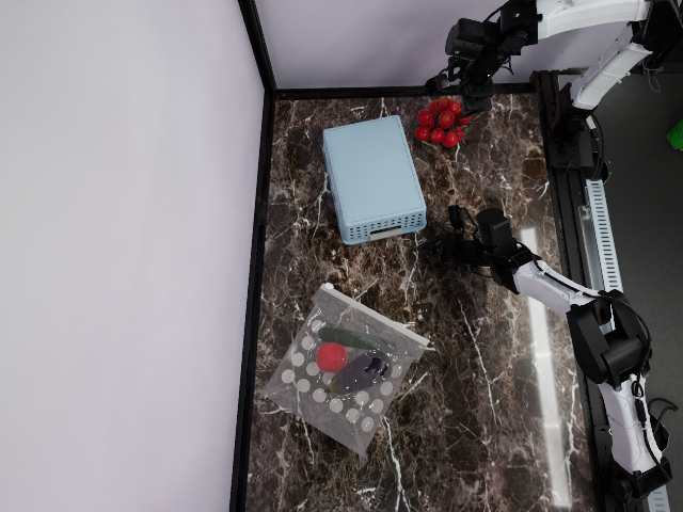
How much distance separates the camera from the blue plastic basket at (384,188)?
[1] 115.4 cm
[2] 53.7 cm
[1] 115.4 cm
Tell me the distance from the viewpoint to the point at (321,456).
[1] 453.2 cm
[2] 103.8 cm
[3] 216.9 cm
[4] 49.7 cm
[2] 103.8 cm
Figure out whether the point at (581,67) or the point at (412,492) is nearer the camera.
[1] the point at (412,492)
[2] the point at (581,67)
[1] the point at (412,492)
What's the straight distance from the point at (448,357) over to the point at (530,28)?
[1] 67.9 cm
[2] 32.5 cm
[1] 67.9 cm
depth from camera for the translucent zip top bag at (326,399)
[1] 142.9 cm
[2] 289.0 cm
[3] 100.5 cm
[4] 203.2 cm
[3] 100.5 cm
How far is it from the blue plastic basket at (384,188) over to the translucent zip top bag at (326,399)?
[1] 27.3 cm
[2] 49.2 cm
[2] 49.2 cm
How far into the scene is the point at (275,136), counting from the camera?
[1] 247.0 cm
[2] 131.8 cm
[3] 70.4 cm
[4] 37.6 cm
[2] 131.8 cm
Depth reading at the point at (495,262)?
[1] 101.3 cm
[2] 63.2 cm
[1] 101.3 cm
